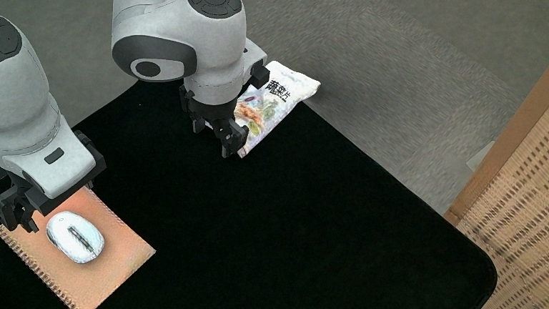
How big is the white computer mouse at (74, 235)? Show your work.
Physical span ~ 9.7 cm
Opposite edges: (52, 217), (98, 255)
Apparent span = sqrt((98 - 52)**2 + (255 - 217)**2) = 60 px
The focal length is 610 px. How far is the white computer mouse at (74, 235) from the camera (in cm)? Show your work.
Distance = focal length * physical span / apparent span = 610 * 9.7 / 60 = 98.6 cm
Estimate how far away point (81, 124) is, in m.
1.083
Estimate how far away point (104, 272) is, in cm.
94.5
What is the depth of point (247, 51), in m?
0.926
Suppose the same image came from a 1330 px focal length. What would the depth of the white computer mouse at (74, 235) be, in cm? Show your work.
Distance = focal length * physical span / apparent span = 1330 * 9.7 / 60 = 215.0 cm
